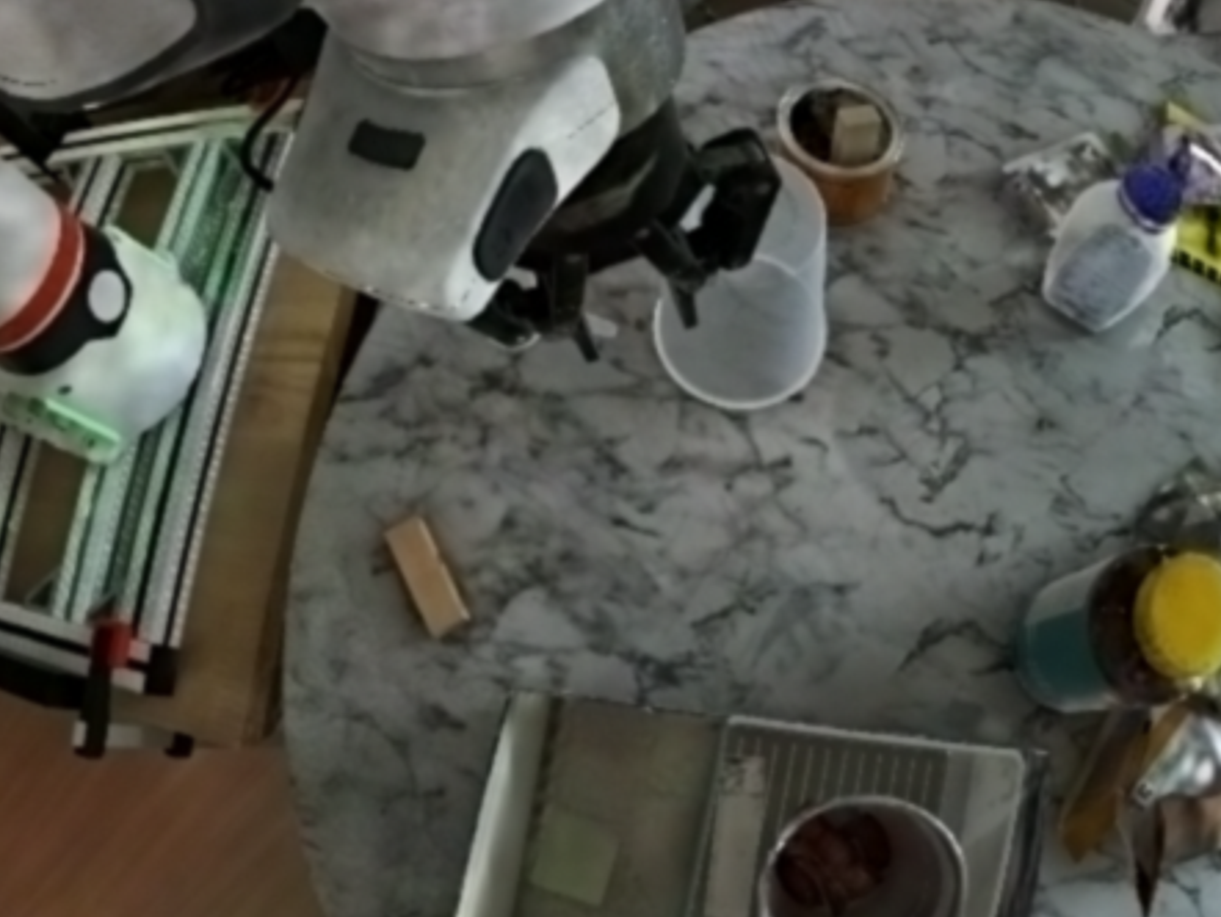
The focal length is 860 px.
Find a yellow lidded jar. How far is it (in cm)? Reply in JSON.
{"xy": [1075, 620], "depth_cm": 35.2}
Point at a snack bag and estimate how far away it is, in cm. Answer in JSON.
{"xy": [1203, 799], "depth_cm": 35.7}
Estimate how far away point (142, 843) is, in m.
1.345
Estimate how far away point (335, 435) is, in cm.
59.4
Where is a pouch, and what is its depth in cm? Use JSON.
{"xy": [1216, 164], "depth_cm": 43.7}
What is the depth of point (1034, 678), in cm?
41.3
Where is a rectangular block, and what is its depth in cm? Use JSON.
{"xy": [448, 617], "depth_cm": 52.4}
